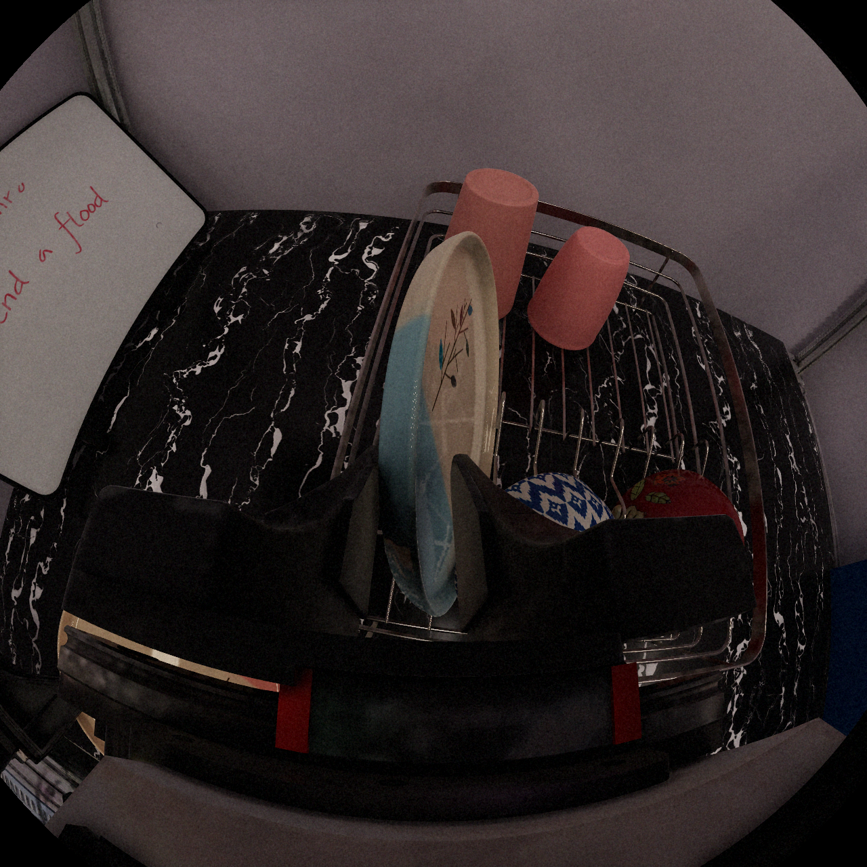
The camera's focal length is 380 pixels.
fingertip plane to the metal wire dish rack seen at (617, 229):
288 mm.
forward reach from fingertips to pixel (441, 386):
37 mm.
pixel (441, 386) offset from gripper (L/R):
Right 9 mm.
gripper approach offset of pixel (456, 227):
223 mm.
lateral move to align with the metal wire dish rack seen at (617, 229):
Right 194 mm.
